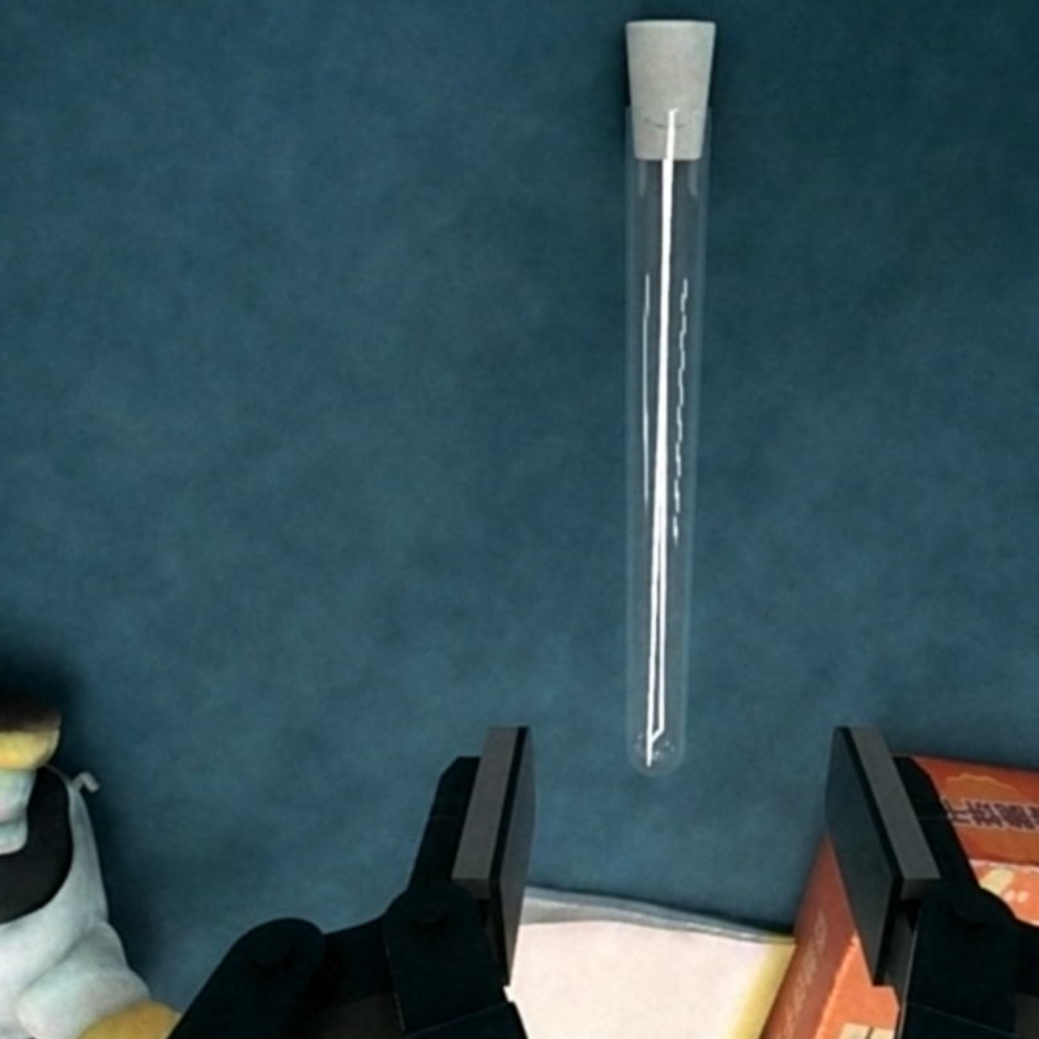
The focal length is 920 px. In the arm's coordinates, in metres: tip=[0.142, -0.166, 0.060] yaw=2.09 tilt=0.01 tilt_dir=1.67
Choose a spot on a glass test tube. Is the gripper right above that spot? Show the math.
Glass test tube: pixel (667, 553)
Spot straight below the gripper: (659, 521)
Offset right in the image ~ 0.002 m
Offset up in the image ~ -0.010 m
Image right, in the arm's axes = (cos(yaw), sin(yaw)) = (cos(2.09), sin(2.09)) = (-0.496, 0.868)
Image up, in the arm's axes = (-sin(yaw), cos(yaw)) = (-0.868, -0.496)
Move = offset right * image right + offset up * image up = 0.002 * (-0.496, 0.868) + (-0.010) * (-0.868, -0.496) = (0.008, 0.007) m
Target = tip + move = (0.142, -0.166) + (0.008, 0.007) = (0.150, -0.159) m
Distance to move = sqrt(0.008**2 + 0.007**2) = 0.011 m
Lined up (within 0.02 m)? 0.011 < 0.02, so yes
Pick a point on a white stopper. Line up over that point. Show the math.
White stopper: pixel (671, 56)
Spot straight below the gripper: (659, 521)
Offset right in the image ~ 0.001 m
Offset up in the image ~ 0.110 m
Image right, in the arm's axes = (cos(yaw), sin(yaw)) = (cos(2.09), sin(2.09)) = (-0.496, 0.868)
Image up, in the arm's axes = (-sin(yaw), cos(yaw)) = (-0.868, -0.496)
Move = offset right * image right + offset up * image up = 0.001 * (-0.496, 0.868) + 0.110 * (-0.868, -0.496) = (-0.096, -0.054) m
Target = tip + move = (0.142, -0.166) + (-0.096, -0.054) = (0.046, -0.220) m
Distance to move = sqrt((-0.096)**2 + (-0.054)**2) = 0.110 m
Lined up before the move (within 0.02 m)? 0.110 >= 0.02, so no
